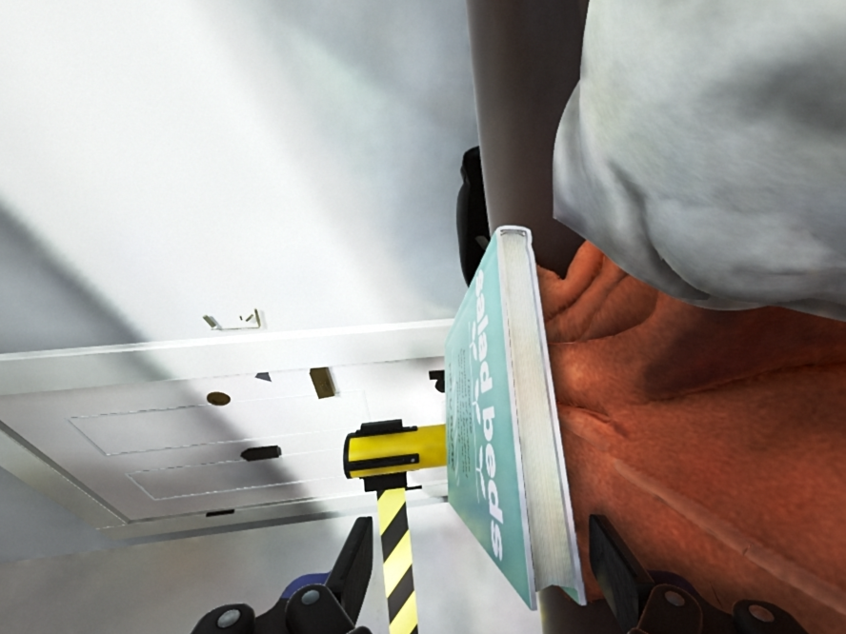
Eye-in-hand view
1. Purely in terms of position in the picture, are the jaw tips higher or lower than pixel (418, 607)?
Higher.
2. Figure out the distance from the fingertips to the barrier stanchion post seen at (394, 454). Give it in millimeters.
416 millimeters.
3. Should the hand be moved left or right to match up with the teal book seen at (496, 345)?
Right.
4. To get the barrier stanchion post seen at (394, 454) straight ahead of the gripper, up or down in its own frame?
Down.
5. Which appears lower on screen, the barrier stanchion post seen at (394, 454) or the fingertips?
The fingertips.
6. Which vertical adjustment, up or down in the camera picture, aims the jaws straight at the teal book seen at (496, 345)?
Up.
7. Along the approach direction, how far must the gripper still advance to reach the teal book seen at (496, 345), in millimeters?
20 millimeters.
